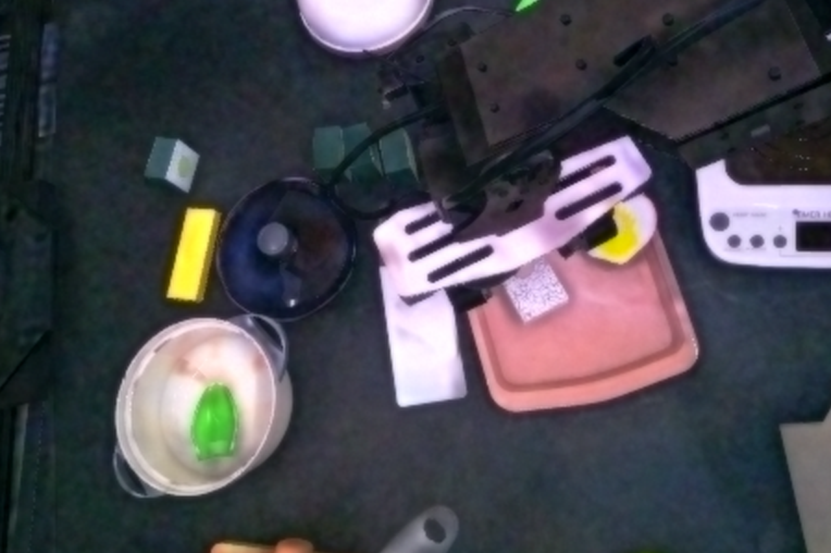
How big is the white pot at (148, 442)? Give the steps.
Actual size ≈ 12.2 cm
Edge pixels: (116, 409), (292, 401)
Size in the image = √((292 - 116)² + (409 - 401)²) = 176 px
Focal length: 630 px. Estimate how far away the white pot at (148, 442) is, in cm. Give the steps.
Distance from the camera = focal length · actual size / size in the image = 630 · 12.2 / 176 = 43.7 cm
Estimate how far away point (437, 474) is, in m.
0.450
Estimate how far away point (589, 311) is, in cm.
46.5
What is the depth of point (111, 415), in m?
0.504
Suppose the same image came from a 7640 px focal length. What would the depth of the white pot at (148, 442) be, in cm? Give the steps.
Distance from the camera = focal length · actual size / size in the image = 7640 · 12.2 / 176 = 529.6 cm
